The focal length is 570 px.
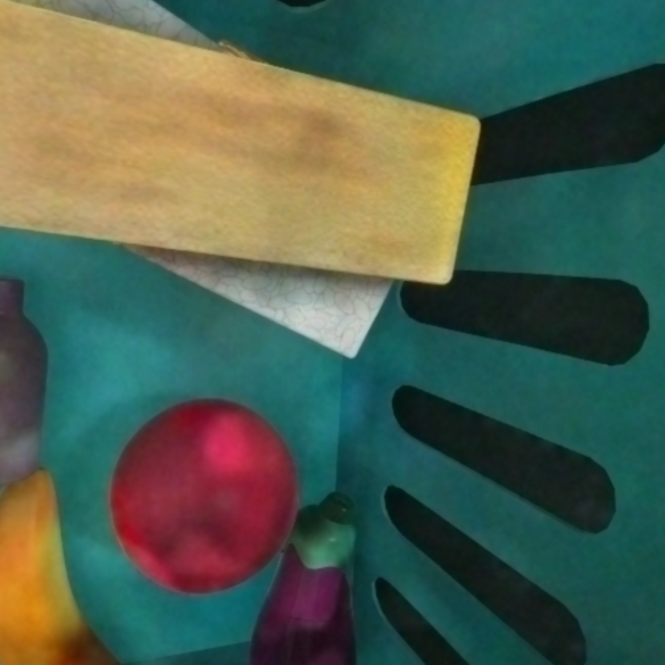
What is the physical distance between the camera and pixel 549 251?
0.112 meters

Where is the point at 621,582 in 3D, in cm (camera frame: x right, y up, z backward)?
(5.2, -4.5, -10.1)

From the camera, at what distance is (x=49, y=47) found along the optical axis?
0.222 ft

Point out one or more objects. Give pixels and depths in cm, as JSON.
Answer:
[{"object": "orange brown food", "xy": [39, 598], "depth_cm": 12.9}]

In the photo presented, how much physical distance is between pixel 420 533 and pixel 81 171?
0.522 feet

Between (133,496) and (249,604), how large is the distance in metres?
0.076

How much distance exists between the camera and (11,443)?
0.397 ft

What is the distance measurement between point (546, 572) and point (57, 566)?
0.375 ft

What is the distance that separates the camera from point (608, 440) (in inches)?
4.05

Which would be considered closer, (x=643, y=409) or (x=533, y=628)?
(x=643, y=409)

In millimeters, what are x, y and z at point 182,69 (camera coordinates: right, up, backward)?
(-19, 33, -73)

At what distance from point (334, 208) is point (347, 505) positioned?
9.9 cm

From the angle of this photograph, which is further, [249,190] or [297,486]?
[297,486]

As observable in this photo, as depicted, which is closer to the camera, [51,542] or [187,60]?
[187,60]

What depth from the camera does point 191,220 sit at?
7.6 centimetres

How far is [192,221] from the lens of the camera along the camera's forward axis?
0.076m

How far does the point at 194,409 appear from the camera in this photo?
127mm

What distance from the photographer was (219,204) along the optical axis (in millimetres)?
77
